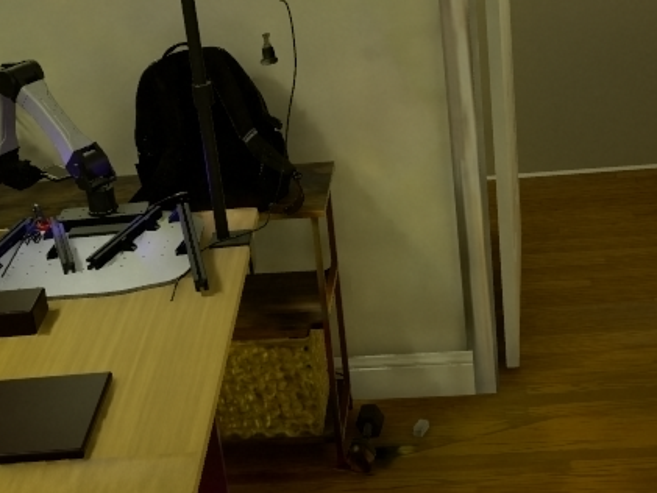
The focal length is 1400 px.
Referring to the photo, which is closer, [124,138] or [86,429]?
[86,429]

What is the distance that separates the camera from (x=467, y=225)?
12.655ft

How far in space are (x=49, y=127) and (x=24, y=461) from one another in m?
1.10

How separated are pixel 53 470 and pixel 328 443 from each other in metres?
1.84

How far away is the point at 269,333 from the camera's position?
13.012 ft

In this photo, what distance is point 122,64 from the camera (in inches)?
147.52

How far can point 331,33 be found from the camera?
3671 mm

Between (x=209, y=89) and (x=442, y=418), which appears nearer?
(x=209, y=89)

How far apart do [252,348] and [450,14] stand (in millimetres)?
1008

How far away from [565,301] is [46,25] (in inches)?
75.58

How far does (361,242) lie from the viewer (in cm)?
390.7

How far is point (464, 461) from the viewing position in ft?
12.35

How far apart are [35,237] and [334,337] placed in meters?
1.21

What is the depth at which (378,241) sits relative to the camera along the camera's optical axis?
12.805 feet

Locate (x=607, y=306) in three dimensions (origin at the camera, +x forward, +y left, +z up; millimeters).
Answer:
(4527, -893, -193)

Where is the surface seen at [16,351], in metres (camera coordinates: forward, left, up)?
(2.551, 0.576, -0.195)

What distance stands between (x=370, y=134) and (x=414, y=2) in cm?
37.7

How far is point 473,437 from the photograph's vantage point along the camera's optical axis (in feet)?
12.70

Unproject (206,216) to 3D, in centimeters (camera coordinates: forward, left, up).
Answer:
(312.2, 27.3, 6.8)

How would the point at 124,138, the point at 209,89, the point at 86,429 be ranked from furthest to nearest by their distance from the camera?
1. the point at 124,138
2. the point at 209,89
3. the point at 86,429

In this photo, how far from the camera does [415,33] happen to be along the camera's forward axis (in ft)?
12.02

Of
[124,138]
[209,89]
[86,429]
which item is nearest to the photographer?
[86,429]
